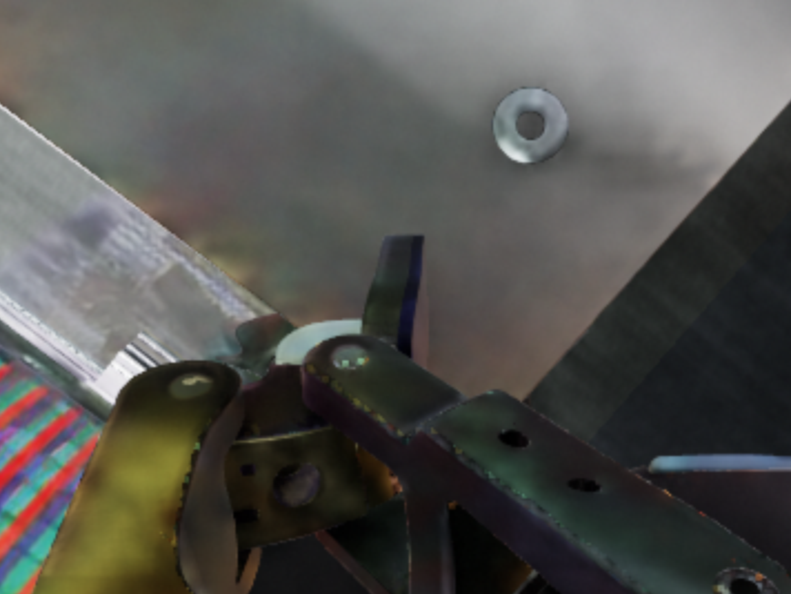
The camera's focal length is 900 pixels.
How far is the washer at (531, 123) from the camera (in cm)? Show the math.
Actual size ≈ 1.9 cm
Endpoints: (502, 153), (557, 98)
Apparent size = √((557 - 502)² + (153 - 98)²) = 78 px
Distance = focal length · actual size / apparent size = 900 · 1.9 / 78 = 21.9 cm
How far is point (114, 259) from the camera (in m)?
1.094
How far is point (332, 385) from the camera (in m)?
0.106
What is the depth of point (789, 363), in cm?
111.8
